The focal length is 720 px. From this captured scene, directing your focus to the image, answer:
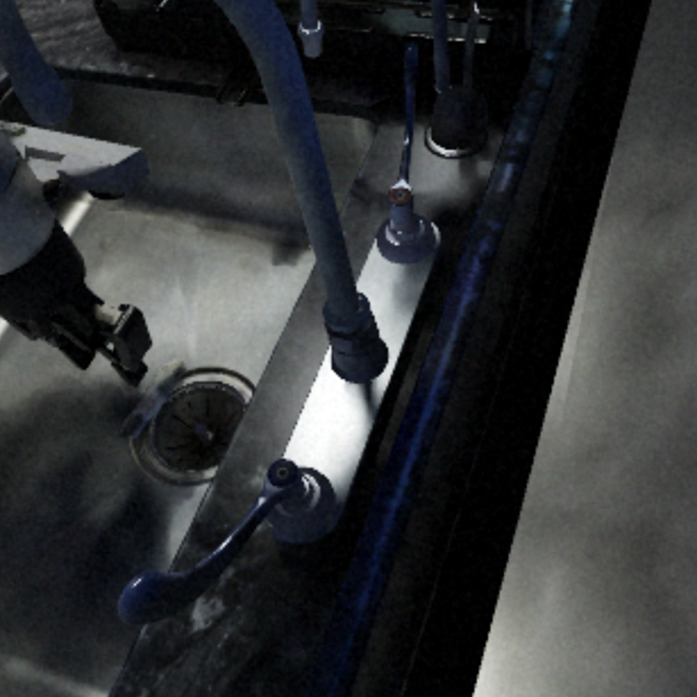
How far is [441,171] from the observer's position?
0.577 meters

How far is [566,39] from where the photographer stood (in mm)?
486

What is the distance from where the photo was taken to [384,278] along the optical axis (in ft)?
1.634

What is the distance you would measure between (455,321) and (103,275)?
51.1 centimetres

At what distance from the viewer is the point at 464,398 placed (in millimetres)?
396

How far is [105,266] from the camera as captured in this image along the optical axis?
78.2cm

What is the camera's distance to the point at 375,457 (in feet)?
1.466

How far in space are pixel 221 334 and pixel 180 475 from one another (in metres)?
0.147

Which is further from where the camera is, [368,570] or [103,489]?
[103,489]

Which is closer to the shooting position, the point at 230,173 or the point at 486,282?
the point at 486,282

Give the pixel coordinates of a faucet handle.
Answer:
(155,593)

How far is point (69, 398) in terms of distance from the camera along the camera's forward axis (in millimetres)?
697

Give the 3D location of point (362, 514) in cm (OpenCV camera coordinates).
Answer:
(0.8, 10.0, 42.8)

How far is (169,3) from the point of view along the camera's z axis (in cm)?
74.0

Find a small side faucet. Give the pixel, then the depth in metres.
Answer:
[448, 116], 0.562 metres

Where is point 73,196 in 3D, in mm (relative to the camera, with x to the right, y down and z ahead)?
(-303, -167, 834)

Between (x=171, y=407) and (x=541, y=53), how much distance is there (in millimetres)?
435

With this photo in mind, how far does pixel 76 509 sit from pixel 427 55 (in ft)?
1.582

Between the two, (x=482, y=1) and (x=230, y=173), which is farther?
(x=230, y=173)
